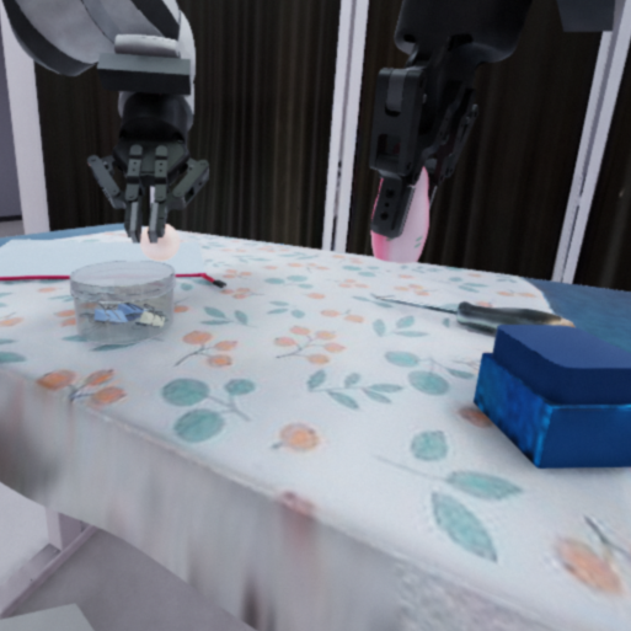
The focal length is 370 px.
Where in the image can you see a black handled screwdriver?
(525,316)

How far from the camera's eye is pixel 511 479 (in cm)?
23.3

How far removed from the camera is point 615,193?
90.5 centimetres

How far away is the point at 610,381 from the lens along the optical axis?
23.1 cm

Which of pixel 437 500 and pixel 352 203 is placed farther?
pixel 352 203

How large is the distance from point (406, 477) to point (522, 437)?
8.0 centimetres

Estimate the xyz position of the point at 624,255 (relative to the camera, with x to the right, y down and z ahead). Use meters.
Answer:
(0.680, -0.152, 0.919)

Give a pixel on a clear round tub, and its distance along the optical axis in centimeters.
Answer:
(156, 320), 33.5 centimeters

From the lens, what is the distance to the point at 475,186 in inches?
37.20

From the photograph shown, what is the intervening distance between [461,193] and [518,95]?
25.2 centimetres

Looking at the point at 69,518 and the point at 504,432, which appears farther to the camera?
the point at 69,518

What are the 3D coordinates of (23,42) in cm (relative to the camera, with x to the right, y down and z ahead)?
(-32.4, -30.4, 33.6)

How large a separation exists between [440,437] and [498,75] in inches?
36.96

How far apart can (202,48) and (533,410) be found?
1.10m

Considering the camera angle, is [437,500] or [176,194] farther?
[176,194]

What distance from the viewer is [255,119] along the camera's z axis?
92.3 centimetres

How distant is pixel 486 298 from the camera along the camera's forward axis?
0.54m

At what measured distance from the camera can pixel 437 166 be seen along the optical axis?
280mm

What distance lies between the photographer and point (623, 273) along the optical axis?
930 millimetres

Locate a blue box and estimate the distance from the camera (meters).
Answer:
(529,370), 0.244 meters
